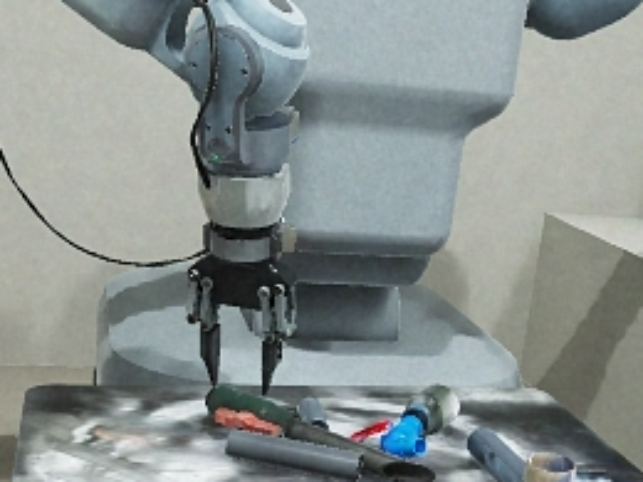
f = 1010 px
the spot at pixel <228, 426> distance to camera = 95.6 centimeters
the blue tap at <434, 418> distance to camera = 100.2 centimeters
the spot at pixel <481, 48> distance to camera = 109.8 centimeters
